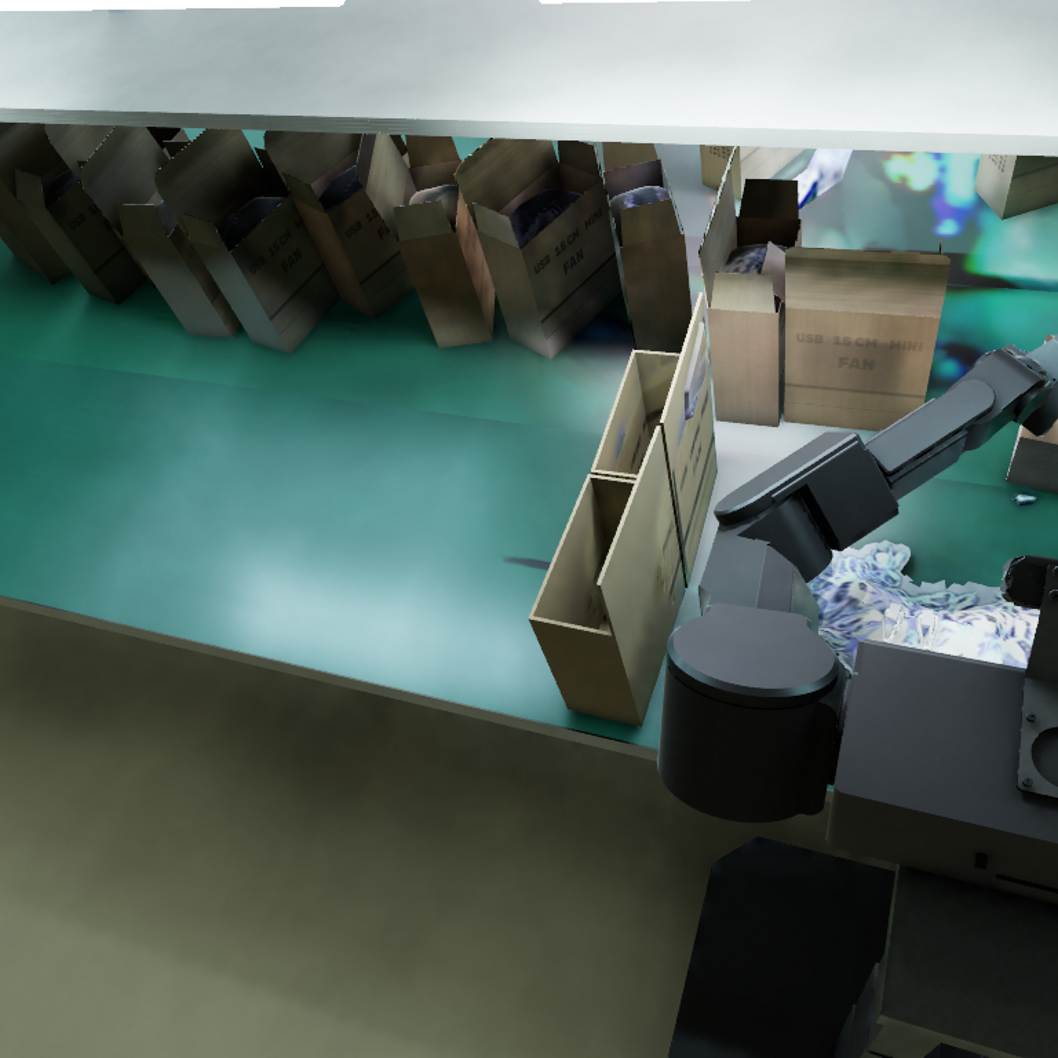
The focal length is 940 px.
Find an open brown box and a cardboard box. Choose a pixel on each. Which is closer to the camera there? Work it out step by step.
Open brown box: at (885, 329), depth ≈ 122.0 cm
Cardboard box: at (598, 656), depth ≈ 104.1 cm
Depths: 104.1 < 122.0
Closer to the camera: cardboard box
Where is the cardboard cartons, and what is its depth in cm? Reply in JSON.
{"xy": [683, 418], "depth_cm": 110.3}
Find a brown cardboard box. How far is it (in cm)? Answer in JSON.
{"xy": [285, 262], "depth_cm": 162.2}
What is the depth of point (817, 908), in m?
1.468
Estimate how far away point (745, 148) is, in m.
1.657
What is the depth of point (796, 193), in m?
1.319
